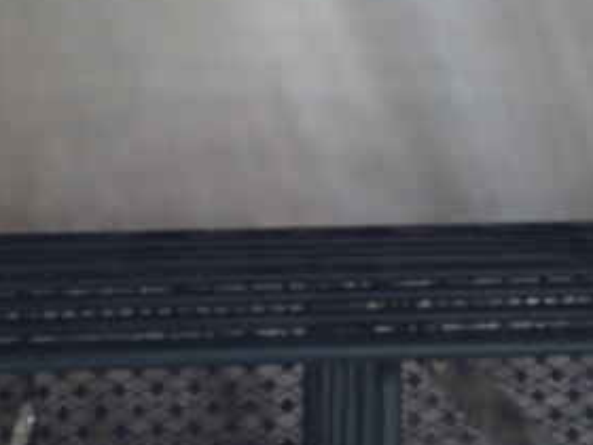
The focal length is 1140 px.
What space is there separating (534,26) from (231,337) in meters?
0.156

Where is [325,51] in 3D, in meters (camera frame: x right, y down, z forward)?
(0.007, -0.040, 0.266)

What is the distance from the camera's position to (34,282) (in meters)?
0.188

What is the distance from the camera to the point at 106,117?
26.2 cm

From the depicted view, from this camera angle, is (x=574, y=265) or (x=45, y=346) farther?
(x=574, y=265)

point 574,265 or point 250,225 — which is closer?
point 574,265

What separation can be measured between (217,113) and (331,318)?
115mm

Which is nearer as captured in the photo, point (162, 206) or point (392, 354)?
point (392, 354)

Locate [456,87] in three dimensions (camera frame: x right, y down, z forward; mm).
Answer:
(38, -32, 271)

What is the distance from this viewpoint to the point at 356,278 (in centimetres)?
19.3

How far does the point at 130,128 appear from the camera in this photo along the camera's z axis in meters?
0.263

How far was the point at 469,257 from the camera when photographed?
0.210 metres

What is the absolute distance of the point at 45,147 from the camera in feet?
0.858

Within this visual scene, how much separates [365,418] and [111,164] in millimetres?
120

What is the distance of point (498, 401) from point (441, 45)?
96 mm

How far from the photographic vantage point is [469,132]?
27.3 cm

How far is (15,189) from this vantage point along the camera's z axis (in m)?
0.262
